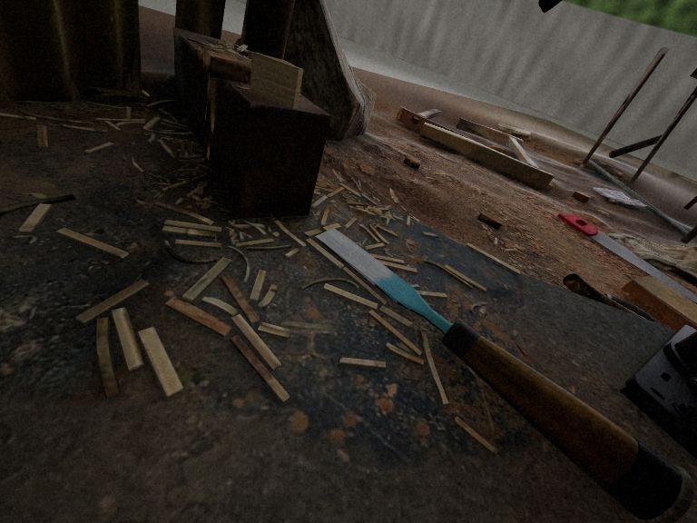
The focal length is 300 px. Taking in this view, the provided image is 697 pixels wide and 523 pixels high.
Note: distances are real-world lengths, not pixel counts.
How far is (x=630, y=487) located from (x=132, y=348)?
29.3cm

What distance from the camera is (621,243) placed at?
1054 mm

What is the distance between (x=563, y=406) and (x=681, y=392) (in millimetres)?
160

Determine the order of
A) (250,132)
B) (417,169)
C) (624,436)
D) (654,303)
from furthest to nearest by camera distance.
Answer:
(417,169) → (654,303) → (250,132) → (624,436)

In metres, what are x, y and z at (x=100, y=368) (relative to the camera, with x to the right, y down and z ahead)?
(-0.132, 0.056, 0.160)

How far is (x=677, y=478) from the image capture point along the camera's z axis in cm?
16.7

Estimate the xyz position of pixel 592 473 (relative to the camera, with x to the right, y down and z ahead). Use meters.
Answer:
(0.148, 0.128, 0.183)

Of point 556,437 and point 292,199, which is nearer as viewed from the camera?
point 556,437

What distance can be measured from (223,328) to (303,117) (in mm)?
188

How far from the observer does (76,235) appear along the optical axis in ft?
0.729

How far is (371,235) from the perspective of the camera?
342mm

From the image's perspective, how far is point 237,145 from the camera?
27.3 cm

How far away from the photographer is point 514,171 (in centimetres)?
153.3

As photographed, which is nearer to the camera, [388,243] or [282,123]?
[282,123]

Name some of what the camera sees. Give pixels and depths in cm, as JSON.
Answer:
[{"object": "wooden beam", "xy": [266, 159], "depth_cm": 27.3}, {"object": "chisel", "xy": [579, 438], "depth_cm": 18.4}]

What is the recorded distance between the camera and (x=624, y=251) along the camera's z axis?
1.004m

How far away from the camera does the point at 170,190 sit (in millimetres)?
301

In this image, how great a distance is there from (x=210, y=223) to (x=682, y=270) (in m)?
1.364
